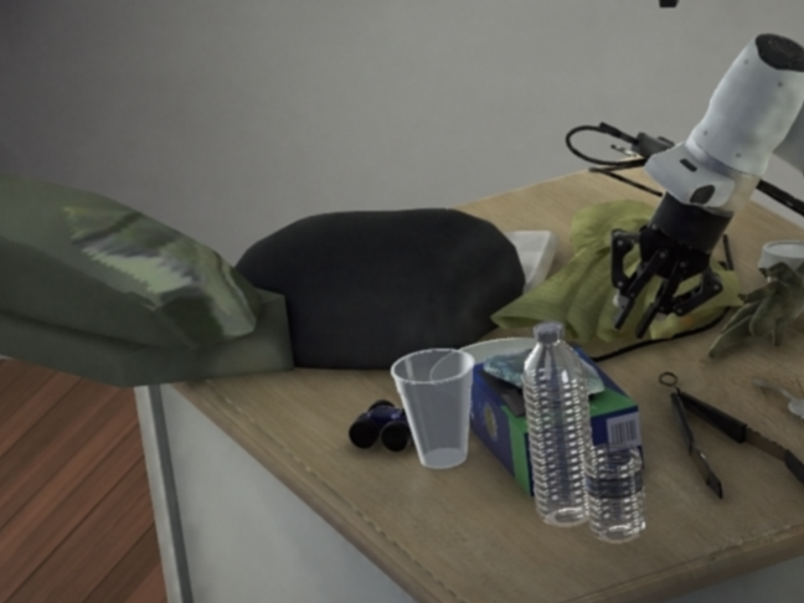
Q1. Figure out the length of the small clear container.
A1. 10 cm.

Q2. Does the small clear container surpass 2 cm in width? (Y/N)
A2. Y.

